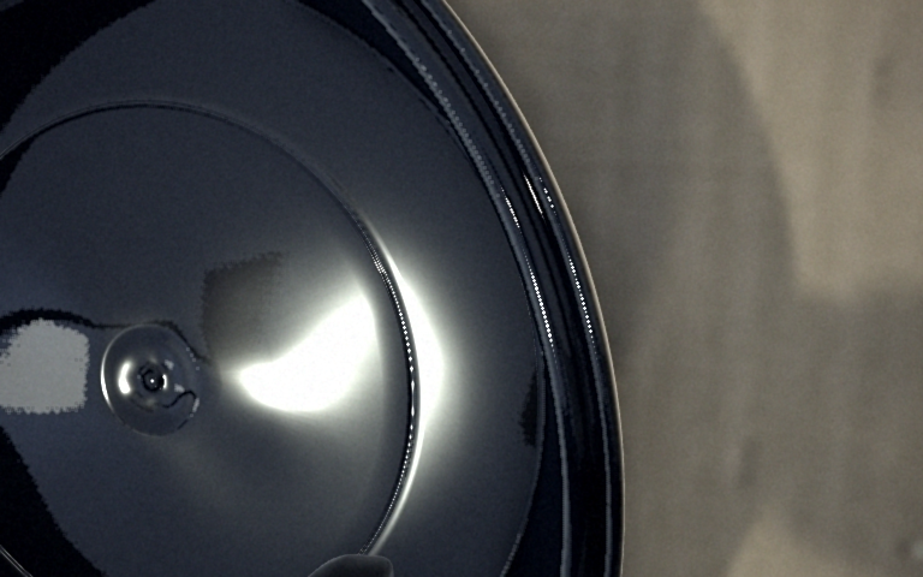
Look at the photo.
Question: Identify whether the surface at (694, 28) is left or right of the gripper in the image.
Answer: right

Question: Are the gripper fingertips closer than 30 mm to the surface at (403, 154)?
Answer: no

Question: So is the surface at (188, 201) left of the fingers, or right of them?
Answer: left

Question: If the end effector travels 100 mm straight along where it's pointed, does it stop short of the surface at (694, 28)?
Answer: no

